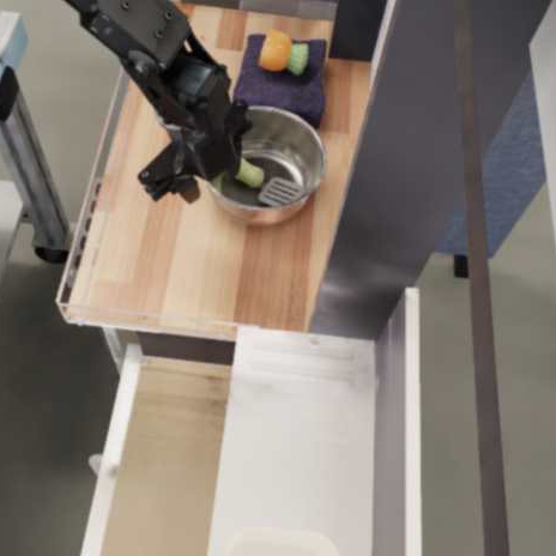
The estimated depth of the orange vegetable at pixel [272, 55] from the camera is 65 centimetres.
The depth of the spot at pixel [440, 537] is 99 centimetres.
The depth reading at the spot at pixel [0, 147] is 87 centimetres.
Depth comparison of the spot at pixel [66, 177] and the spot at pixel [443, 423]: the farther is the spot at pixel [66, 177].
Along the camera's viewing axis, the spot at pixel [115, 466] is 57 centimetres out.
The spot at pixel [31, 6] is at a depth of 147 centimetres.
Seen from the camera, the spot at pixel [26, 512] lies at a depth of 96 centimetres.
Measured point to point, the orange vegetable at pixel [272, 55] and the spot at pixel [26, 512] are 73 centimetres apart.
